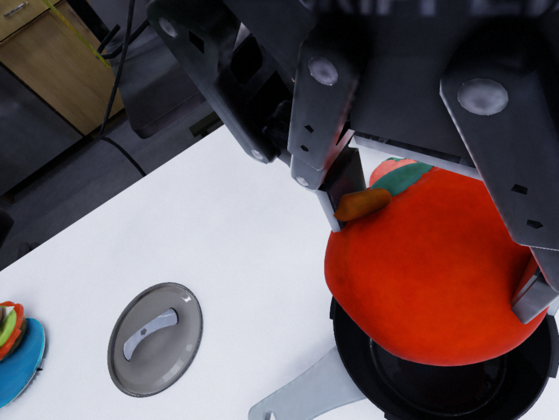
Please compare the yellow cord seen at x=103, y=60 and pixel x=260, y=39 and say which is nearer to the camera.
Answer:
pixel x=260, y=39
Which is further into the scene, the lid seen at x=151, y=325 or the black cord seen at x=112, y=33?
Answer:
the black cord
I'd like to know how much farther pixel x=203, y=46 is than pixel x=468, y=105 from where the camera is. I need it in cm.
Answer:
3.9 cm
